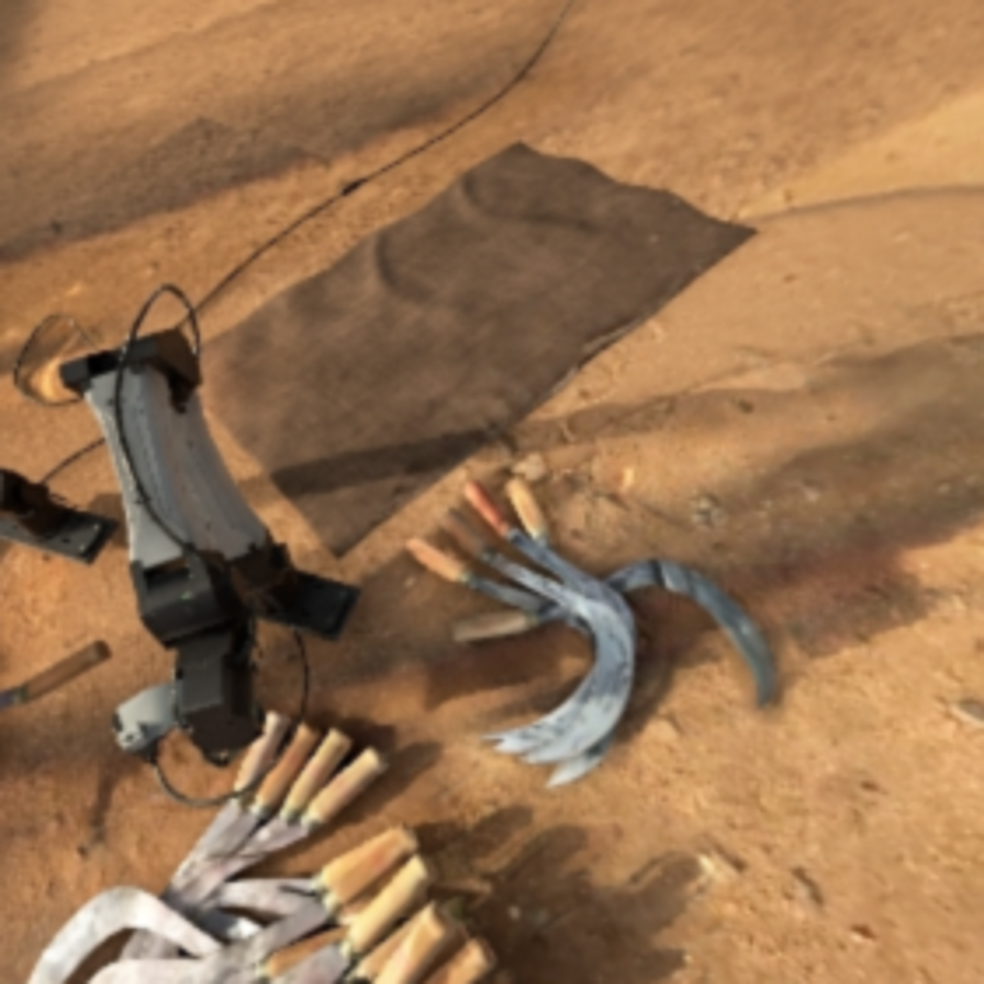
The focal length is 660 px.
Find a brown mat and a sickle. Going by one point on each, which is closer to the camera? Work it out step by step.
Brown mat: pixel (488, 351), depth ≈ 116.9 cm
Sickle: pixel (348, 782), depth ≈ 78.5 cm
Comparison: 78.5 < 116.9
Closer to the camera: sickle
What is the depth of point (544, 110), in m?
1.608
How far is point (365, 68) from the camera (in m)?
1.922
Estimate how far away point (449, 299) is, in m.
1.266
